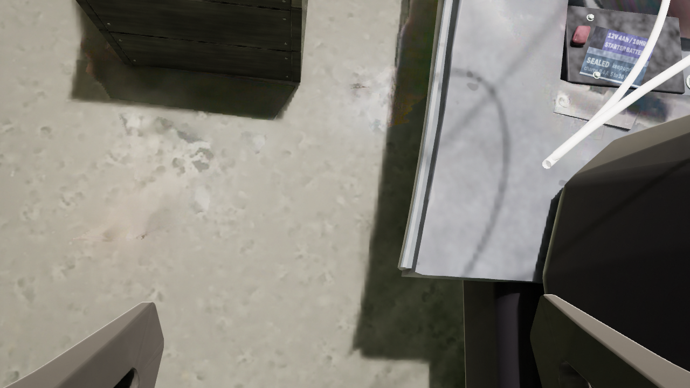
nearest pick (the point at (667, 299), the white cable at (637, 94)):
the white cable at (637, 94)
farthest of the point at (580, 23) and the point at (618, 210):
the point at (580, 23)
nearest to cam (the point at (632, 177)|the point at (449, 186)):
the point at (632, 177)
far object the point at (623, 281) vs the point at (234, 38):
the point at (234, 38)
